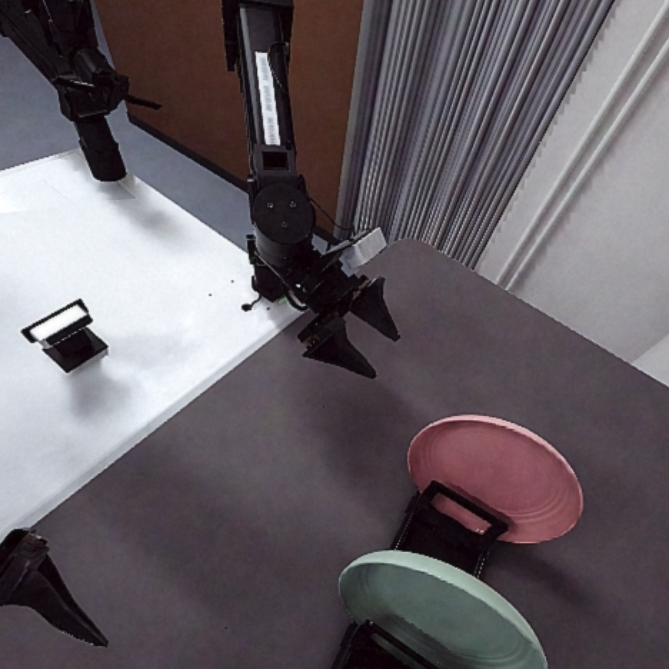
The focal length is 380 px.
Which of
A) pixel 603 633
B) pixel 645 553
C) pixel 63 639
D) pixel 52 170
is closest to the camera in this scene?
pixel 63 639

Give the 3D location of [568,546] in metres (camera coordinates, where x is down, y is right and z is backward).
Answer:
(0.295, 0.325, -0.491)

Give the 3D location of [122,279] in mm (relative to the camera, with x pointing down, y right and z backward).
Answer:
(-94, -376, -723)

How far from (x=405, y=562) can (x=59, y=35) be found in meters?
0.88

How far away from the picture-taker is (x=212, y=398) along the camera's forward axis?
0.59 m

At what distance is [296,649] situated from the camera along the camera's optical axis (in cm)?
40.3

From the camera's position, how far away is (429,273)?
2.728 ft

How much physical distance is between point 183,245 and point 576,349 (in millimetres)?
808

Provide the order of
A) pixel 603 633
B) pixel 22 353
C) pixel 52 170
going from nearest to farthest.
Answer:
1. pixel 603 633
2. pixel 22 353
3. pixel 52 170

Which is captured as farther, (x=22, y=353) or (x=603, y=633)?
(x=22, y=353)

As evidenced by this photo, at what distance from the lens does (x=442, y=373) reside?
66.2cm

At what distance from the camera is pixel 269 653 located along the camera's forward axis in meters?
0.40

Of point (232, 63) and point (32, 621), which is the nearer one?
point (32, 621)

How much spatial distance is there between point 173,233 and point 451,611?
2.601 ft

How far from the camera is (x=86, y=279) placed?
0.71m

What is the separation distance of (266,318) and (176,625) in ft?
1.49

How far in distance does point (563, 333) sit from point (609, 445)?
0.24 metres

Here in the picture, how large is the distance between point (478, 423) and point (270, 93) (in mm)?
457

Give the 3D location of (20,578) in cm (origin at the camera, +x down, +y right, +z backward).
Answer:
(15.4, -19.6, -24.5)

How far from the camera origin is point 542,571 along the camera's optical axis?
469 millimetres

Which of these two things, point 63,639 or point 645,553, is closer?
point 63,639

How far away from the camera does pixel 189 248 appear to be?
0.80 meters

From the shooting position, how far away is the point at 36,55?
2.538ft
